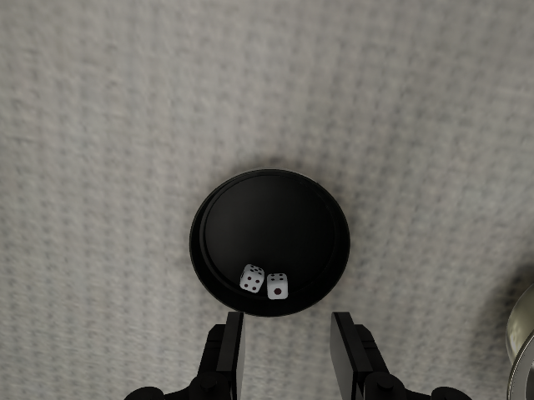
**Is the gap between the fingertips and the black dice container at [318, 242] smaller than 0.1 meters? Write 1 for yes and 0 for no.**
1

**how far to strafe and how far to raise or lower to aim at the surface at [294, 217]
Reply in plain English.**
You'd go 0.006 meters right and 0.034 meters up.

**Should the end effector go left or right so it's aligned with the surface at [260, 312]? Reply in plain English.**
Confirmed: left.

